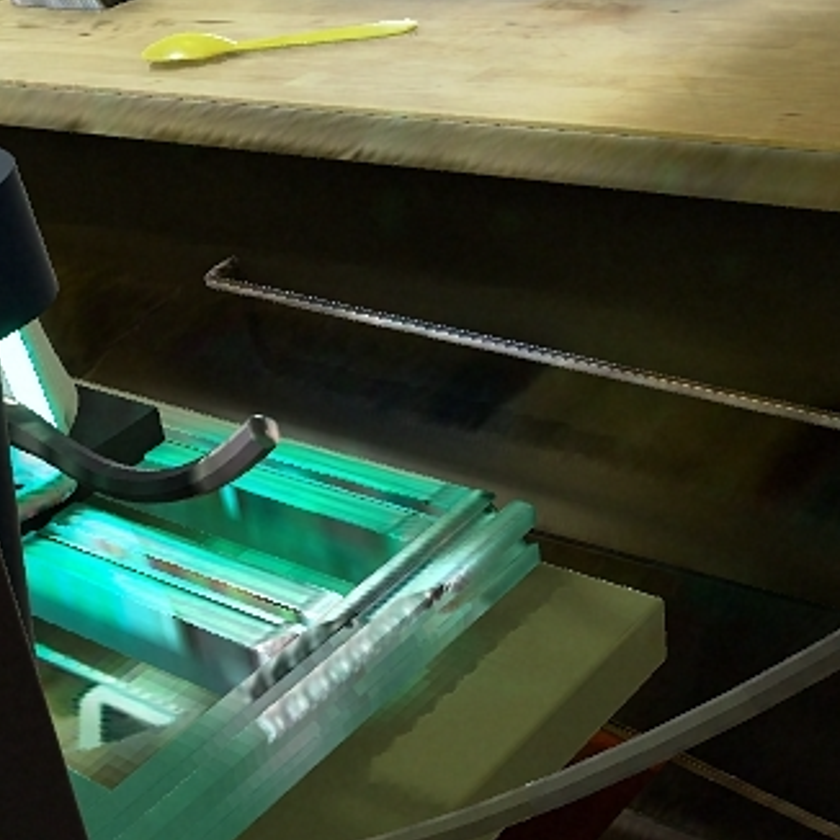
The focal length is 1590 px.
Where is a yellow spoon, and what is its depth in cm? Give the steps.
Pixel: (163, 47)
Edges: (144, 49), (409, 31)
Size in pixels = √((409 - 144)² + (49 - 31)²) = 266 px
Actual size ≈ 15.5 cm
Distance from the camera = focal length × actual size / size in pixels = 1590 × 15.5 / 266 = 92.7 cm
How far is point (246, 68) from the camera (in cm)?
90.2
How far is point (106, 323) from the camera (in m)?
1.09
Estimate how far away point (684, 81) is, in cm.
75.6
